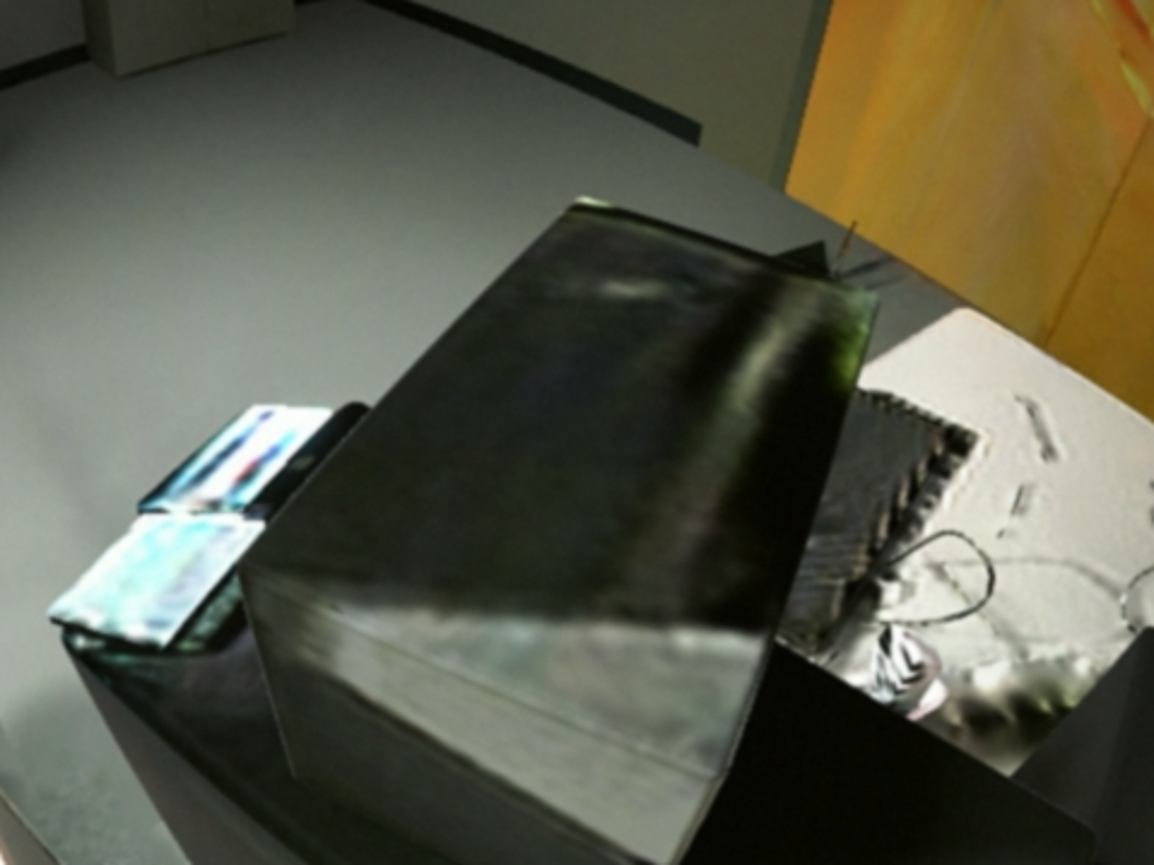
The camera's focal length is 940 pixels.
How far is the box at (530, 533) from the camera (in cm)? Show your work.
Actual span ≈ 12.8 cm
Edges: (325, 459), (780, 624)
Apparent span = √((780 − 325)² + (624 − 459)²) = 484 px
Depth = focal length × actual span ÷ apparent span = 940 × 12.8 ÷ 484 = 24.9 cm
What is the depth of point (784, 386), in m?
0.291
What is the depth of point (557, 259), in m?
0.326
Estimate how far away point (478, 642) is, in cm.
21.4
